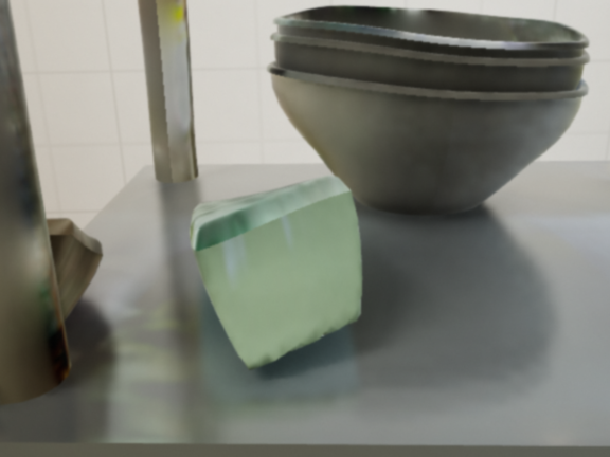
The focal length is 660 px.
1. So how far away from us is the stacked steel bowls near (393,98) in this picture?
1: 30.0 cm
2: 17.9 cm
1: 30.0 cm
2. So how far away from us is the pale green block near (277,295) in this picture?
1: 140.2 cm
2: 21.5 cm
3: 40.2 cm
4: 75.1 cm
2: 21.5 cm
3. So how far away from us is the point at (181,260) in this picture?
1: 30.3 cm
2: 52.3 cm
1: 30.3 cm
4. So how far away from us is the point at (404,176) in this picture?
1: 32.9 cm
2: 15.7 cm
1: 32.9 cm
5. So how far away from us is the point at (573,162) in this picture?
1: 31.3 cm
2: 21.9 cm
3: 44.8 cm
3: 44.8 cm
